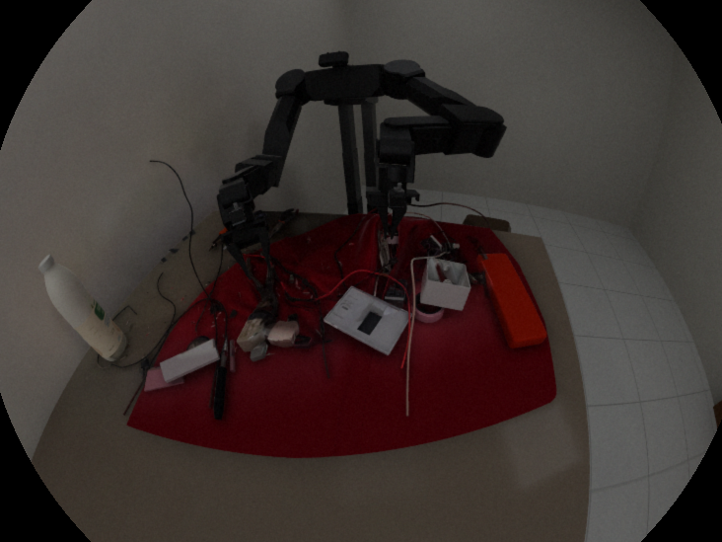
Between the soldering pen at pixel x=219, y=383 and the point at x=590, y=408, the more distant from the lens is the point at x=590, y=408.
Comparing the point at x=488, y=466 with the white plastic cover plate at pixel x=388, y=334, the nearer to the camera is the point at x=488, y=466.
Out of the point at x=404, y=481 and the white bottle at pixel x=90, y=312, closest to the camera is the point at x=404, y=481.
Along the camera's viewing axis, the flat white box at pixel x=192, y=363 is 383 millimetres out.
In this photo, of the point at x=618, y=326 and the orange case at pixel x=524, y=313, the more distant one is the point at x=618, y=326.
